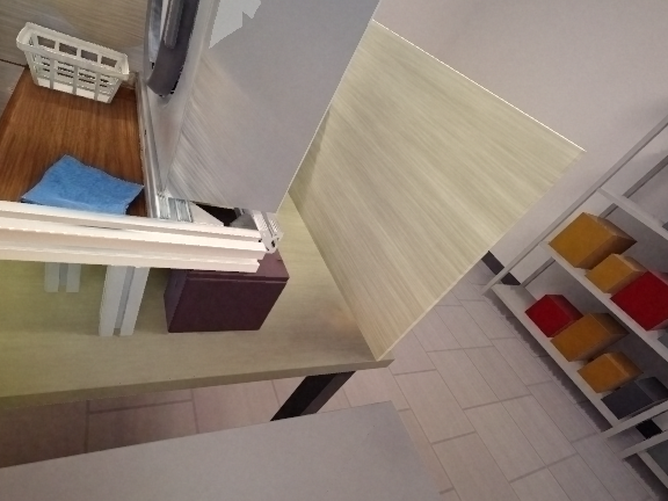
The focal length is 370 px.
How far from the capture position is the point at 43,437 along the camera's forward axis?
0.88 metres

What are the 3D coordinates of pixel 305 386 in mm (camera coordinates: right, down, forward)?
(-61, 282, 758)

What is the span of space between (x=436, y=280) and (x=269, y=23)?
0.40 m

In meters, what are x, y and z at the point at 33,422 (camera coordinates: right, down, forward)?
(-0.806, 0.462, 0.893)

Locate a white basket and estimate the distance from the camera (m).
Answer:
[24, 38], 0.501 m

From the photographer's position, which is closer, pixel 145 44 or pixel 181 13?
pixel 181 13

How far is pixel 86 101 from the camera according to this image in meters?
0.56

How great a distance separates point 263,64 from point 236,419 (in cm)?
114.5

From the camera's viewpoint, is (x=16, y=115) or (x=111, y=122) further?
(x=111, y=122)

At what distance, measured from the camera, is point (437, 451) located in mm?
1519

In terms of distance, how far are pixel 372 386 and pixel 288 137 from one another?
1.39 metres

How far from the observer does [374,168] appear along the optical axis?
2.249ft

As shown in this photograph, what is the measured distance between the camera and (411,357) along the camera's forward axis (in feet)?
6.12

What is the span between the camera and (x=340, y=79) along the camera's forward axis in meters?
0.41

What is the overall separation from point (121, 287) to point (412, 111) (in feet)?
1.68

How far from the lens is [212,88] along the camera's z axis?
0.36 m

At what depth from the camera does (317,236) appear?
0.81m

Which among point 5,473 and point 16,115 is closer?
point 5,473

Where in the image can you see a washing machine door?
[171, 24]
